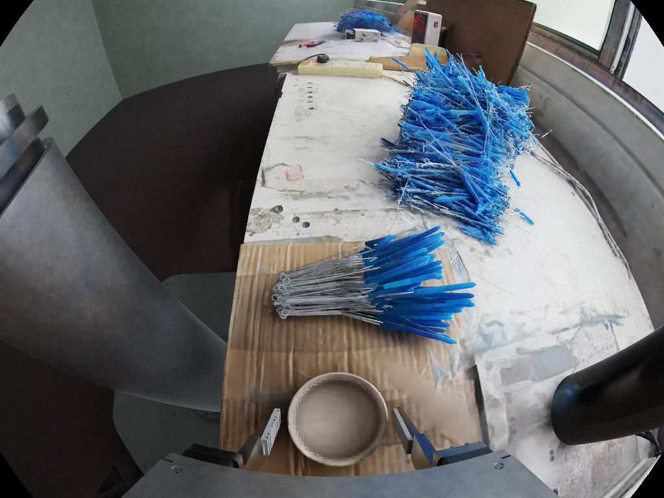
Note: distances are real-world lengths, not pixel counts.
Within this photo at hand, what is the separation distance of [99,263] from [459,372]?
30.8 cm

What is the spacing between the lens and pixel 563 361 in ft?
0.600

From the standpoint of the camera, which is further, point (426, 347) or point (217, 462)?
point (426, 347)

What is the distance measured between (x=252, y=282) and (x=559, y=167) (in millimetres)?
581

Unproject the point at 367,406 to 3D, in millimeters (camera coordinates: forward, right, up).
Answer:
(179, 27, -120)

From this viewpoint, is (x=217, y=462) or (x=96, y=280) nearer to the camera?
(x=217, y=462)

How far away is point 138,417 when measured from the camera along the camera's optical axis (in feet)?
1.430

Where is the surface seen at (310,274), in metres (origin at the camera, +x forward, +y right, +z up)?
(0.222, -0.018, -0.021)

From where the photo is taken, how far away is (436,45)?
26.93 inches

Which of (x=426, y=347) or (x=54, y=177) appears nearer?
(x=54, y=177)

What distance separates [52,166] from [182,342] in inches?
9.39

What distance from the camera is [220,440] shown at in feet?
0.551

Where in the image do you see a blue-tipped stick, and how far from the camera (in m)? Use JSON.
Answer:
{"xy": [386, 266], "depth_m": 0.202}

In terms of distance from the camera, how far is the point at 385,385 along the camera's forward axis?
19.3 cm

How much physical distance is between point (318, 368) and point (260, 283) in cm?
9.9

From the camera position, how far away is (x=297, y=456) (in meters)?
0.159

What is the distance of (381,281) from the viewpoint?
0.691 ft

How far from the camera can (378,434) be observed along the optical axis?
157mm

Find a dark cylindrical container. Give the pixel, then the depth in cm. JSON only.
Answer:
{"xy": [586, 392], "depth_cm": 12.1}
